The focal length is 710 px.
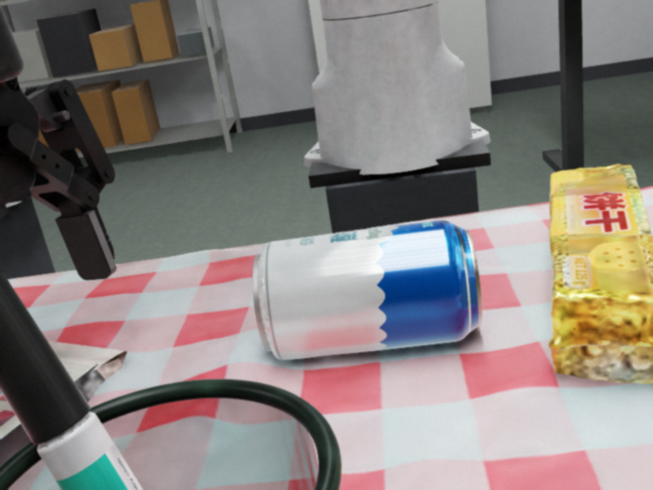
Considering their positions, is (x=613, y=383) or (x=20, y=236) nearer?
(x=613, y=383)

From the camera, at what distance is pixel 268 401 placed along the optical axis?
7.63 inches

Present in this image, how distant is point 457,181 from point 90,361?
0.384 metres

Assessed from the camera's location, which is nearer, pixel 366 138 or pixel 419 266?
pixel 419 266

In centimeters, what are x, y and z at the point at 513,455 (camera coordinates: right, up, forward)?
(7.6, -8.6, 29.0)

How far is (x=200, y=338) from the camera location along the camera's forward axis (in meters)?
0.416

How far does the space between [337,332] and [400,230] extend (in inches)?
2.46

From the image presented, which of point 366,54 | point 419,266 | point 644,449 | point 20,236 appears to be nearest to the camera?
point 644,449

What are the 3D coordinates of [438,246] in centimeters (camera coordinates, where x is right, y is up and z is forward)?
(5.6, -0.1, 35.6)

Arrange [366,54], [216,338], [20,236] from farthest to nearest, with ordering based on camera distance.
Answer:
1. [20,236]
2. [366,54]
3. [216,338]

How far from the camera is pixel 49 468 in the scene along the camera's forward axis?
0.583ft

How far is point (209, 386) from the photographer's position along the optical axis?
20.3cm

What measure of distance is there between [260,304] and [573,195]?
0.195m

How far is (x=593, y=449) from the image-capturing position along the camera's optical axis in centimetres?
28.7

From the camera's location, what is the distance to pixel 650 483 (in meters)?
0.266

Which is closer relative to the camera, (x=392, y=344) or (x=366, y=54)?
(x=392, y=344)

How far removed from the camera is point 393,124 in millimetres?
651

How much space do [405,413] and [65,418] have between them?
0.606 feet

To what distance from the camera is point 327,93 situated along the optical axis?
678mm

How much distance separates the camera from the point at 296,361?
378 mm

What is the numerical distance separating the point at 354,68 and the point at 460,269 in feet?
1.128

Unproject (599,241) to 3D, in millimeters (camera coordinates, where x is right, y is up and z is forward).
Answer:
(137, 2, 358)

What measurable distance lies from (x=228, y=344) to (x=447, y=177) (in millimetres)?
329
